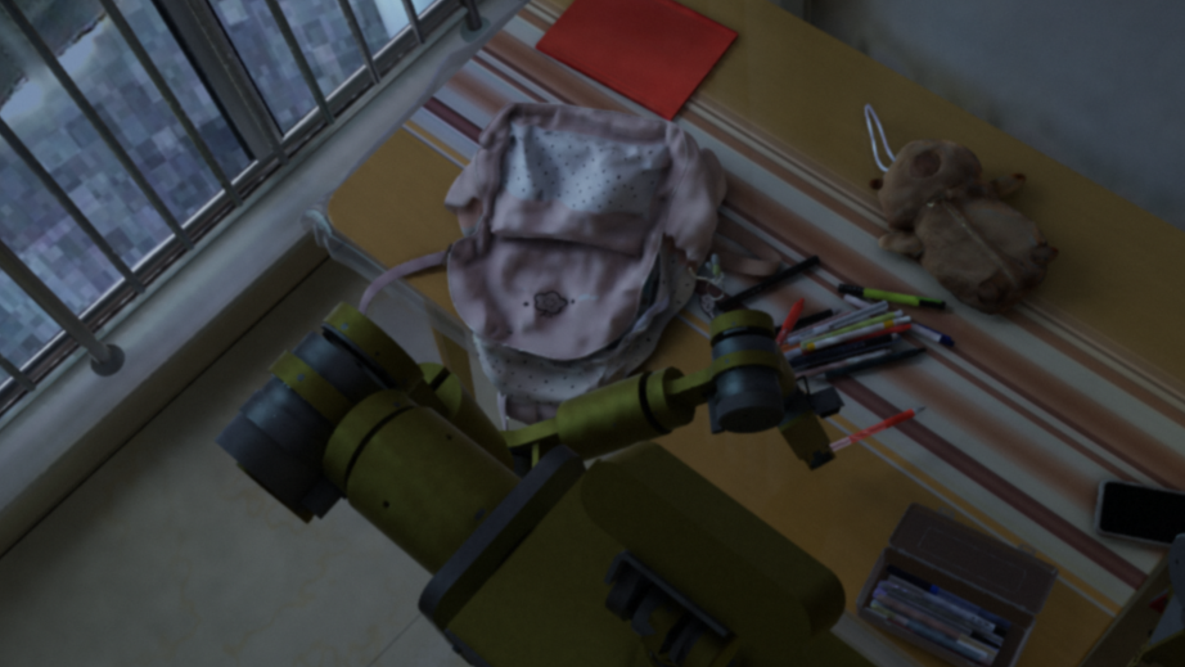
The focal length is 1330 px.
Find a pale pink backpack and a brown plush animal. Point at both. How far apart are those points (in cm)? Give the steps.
Pale pink backpack: pixel (528, 204), depth ≈ 174.9 cm
Brown plush animal: pixel (929, 203), depth ≈ 169.1 cm
Gap in the image plane ≈ 51.4 cm
Depth gap = 174.9 - 169.1 = 5.8 cm
Distance = √(gap in the image plane² + depth gap²) = √(51.4² + 5.8²) = 51.7 cm
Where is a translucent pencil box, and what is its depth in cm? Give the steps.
Pixel: (964, 576)
Edges: (881, 551), (1034, 626)
Size in the image = √((1034 - 881)² + (626 - 551)²) = 170 px
Actual size ≈ 18.8 cm
Distance from the camera = focal length · actual size / size in the image = 1330 · 18.8 / 170 = 147.1 cm
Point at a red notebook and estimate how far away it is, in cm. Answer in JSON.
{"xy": [621, 45], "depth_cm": 193.6}
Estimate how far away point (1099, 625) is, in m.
1.51
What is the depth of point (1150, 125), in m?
1.70
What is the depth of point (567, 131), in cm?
178.8
